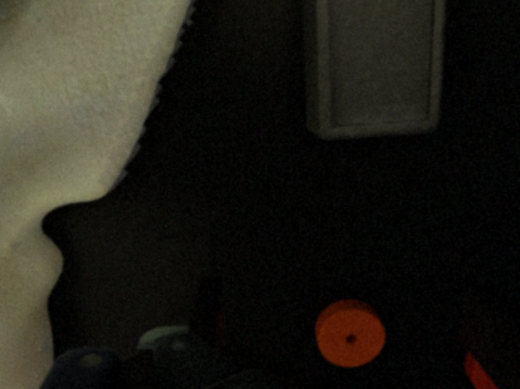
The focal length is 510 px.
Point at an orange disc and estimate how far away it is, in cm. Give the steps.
Pixel: (356, 325)
Edges: (334, 303), (364, 363)
Size in the image = sqrt((364 - 334)^2 + (363 - 303)^2) = 67 px
Physical size ≈ 3.5 cm
Depth = focal length * physical size / size in the image = 510 * 3.5 / 67 = 26.6 cm
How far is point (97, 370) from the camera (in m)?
0.105
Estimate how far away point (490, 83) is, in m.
0.223
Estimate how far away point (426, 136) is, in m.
0.231
